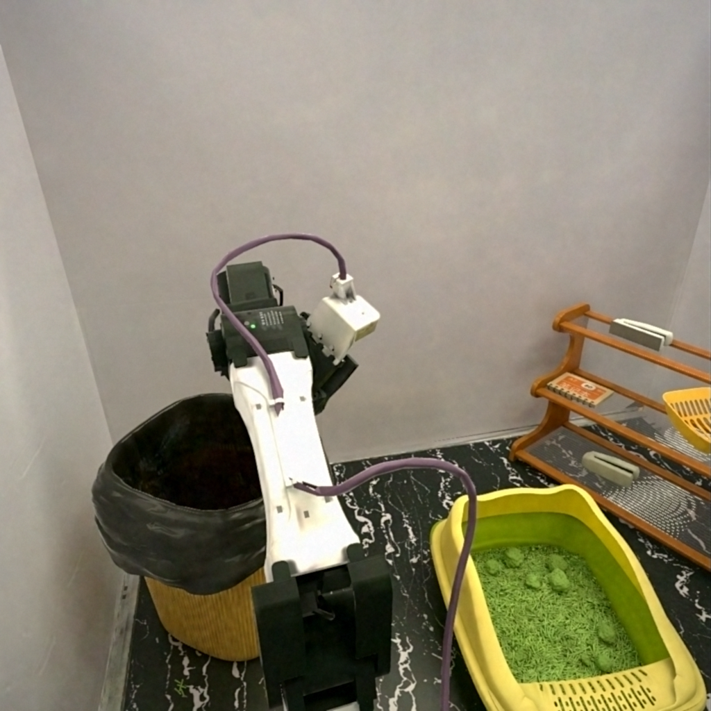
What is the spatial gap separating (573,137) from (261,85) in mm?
553

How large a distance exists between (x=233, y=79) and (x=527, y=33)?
0.47 metres

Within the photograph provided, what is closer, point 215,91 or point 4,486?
point 4,486

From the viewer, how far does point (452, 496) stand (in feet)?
3.67

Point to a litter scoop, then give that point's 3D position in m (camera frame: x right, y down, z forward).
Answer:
(699, 441), at (0.444, 0.111, 0.749)

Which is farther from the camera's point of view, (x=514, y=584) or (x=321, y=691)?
(x=514, y=584)

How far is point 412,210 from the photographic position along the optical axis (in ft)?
3.34

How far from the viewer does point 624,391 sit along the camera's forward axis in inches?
45.42

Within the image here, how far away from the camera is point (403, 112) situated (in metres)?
0.94

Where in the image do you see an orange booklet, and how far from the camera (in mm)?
(589, 395), 1133 mm

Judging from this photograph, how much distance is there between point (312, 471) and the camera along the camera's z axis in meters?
0.42

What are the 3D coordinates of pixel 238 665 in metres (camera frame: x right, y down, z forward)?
(-0.164, 0.435, 0.813)

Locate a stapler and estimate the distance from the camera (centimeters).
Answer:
[630, 473], 109.9 centimeters

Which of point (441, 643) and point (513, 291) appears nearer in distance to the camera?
point (441, 643)

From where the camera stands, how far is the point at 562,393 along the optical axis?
1152mm

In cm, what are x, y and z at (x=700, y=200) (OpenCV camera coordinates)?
(69.6, -31.3, 117.0)

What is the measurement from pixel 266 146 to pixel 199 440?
0.47m

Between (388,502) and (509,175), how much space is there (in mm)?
642

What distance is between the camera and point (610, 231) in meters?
1.15

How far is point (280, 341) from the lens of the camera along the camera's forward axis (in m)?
0.49

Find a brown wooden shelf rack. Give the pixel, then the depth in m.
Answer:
(643, 423), 1.064 m
